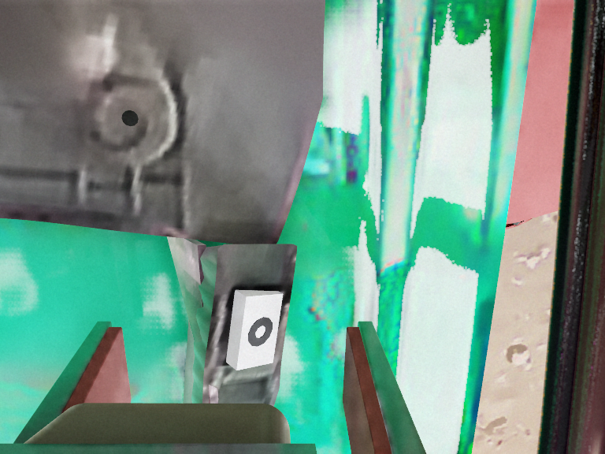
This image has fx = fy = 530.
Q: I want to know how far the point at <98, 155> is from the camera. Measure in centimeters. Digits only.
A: 11.0
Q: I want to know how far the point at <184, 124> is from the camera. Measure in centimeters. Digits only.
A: 10.9
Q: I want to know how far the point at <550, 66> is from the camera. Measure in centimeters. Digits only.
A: 67.5
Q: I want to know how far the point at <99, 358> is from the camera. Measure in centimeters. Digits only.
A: 11.6
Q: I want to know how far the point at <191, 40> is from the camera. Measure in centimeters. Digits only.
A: 10.1
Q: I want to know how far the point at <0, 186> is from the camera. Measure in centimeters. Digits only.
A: 11.1
